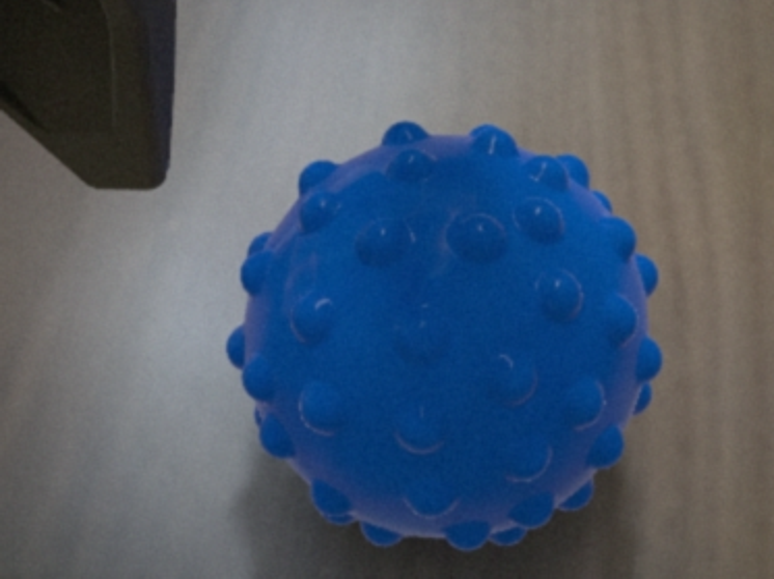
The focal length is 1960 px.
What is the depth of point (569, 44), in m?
0.354
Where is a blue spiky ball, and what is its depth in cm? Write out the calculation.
Location: (428, 370)
Edges: (240, 325), (657, 346)
Apparent span = sqrt((657 - 240)**2 + (346 - 325)**2) = 418 px
Actual span ~ 5.9 cm
Distance from the camera = focal length * actual span / apparent span = 1960 * 5.9 / 418 = 27.7 cm
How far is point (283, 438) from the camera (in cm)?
27.1
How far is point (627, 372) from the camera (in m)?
0.273
